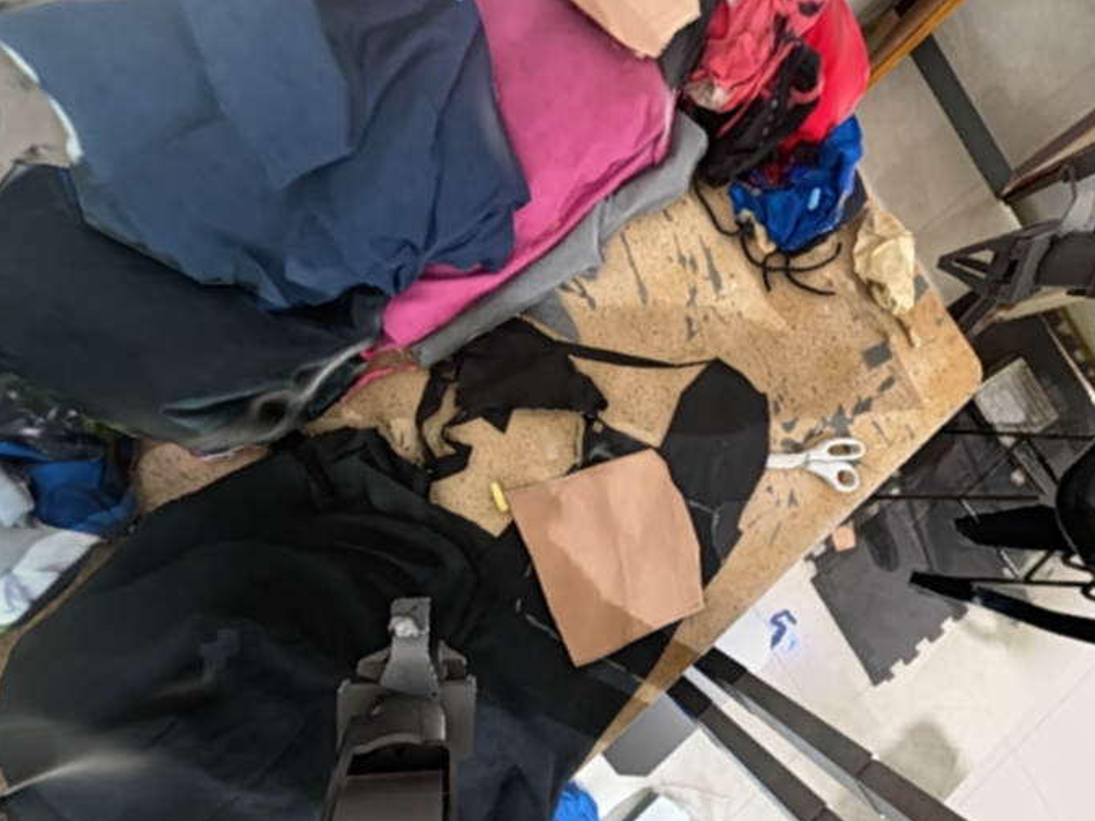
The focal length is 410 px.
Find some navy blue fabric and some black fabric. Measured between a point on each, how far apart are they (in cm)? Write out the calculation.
Navy blue fabric: pixel (318, 150), depth: about 34.1 cm
Black fabric: pixel (218, 349), depth: about 35.4 cm
Offset across the image: about 18.9 cm
Depth offset = 35.4 - 34.1 = 1.3 cm
Straight-line distance = sqrt(offset across the image^2 + depth offset^2) = sqrt(18.9^2 + 1.3^2) = 18.9 cm
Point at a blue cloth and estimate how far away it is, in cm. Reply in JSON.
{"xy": [83, 498], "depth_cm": 43.0}
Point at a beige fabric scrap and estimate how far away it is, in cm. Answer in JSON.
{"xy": [888, 287], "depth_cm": 61.7}
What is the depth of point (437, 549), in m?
0.52
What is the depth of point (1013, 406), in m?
1.54
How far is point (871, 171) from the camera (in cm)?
157.7
